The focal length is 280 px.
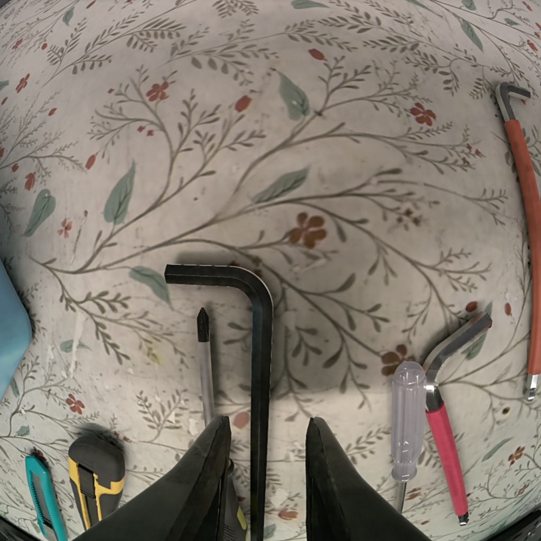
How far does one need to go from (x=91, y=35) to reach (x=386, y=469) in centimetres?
34.1

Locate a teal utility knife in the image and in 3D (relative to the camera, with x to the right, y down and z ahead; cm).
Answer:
(34, 474), at (-18.7, 16.1, 11.7)

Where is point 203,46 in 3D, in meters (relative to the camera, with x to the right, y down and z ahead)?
(-0.037, -0.124, 0.114)

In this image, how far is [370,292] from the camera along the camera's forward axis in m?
0.117

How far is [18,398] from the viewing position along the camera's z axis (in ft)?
0.405

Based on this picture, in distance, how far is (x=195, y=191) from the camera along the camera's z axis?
0.117m

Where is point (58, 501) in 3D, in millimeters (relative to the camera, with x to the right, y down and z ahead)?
(-183, 200, 127)

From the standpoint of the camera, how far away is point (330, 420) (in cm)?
11.9

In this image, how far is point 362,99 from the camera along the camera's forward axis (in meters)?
0.114

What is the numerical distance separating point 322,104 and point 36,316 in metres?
0.195

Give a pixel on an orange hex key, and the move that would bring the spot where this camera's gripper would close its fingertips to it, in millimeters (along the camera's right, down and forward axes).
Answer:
[510, 126], offset (144, -144, 16)

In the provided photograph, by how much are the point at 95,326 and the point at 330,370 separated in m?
0.118

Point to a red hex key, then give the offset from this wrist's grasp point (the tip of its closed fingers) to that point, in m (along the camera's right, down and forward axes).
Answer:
(437, 420), offset (0.084, 0.017, 0.018)

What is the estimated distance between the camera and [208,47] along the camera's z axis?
114mm

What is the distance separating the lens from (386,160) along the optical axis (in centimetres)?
11.5

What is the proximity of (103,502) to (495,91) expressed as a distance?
1.185 feet

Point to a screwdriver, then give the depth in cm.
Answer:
[403, 421], 10.3 cm

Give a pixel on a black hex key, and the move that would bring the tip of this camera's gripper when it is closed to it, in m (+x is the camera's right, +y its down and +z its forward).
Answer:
[258, 332], offset (-0.004, -0.033, 0.020)

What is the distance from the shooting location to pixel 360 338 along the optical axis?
0.386ft
